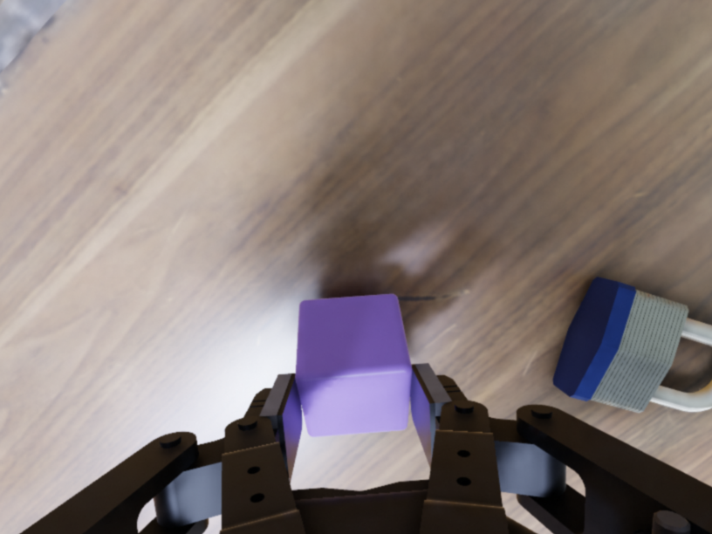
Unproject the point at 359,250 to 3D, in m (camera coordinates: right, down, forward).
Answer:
(0.001, -0.007, 0.195)

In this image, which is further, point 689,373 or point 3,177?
point 689,373

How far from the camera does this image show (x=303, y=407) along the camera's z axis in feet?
0.506

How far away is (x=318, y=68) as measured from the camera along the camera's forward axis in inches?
7.29

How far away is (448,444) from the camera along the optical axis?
0.084 metres

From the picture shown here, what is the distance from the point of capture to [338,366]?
0.145 meters

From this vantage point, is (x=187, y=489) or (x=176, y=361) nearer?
(x=187, y=489)

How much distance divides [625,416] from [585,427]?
0.148 m

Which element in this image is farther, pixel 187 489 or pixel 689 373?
pixel 689 373

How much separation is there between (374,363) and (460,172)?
0.098m

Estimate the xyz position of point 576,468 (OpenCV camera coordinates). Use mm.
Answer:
(47, 43, 87)

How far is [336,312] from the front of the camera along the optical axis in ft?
0.546

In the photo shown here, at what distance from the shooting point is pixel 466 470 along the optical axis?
0.074 metres

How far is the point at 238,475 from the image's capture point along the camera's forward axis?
0.077 metres

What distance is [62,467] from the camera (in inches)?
7.91

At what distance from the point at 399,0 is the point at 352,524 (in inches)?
7.59

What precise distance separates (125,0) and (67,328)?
0.469 ft
